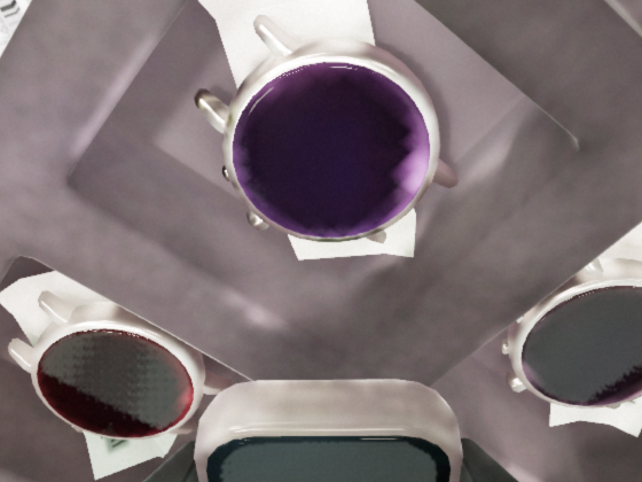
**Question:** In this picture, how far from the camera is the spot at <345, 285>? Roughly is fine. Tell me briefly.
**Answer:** I'd estimate 0.16 meters.

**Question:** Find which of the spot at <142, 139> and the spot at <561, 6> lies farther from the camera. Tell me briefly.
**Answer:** the spot at <142, 139>

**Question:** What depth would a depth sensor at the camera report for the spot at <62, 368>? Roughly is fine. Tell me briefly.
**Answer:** Around 0.17 meters.

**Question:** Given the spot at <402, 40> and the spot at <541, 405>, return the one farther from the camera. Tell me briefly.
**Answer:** The spot at <541, 405> is deeper.

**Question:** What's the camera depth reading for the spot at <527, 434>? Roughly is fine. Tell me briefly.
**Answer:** Its depth is about 0.18 meters.

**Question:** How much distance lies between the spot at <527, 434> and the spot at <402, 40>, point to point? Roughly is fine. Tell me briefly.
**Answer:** It's about 0.10 meters.

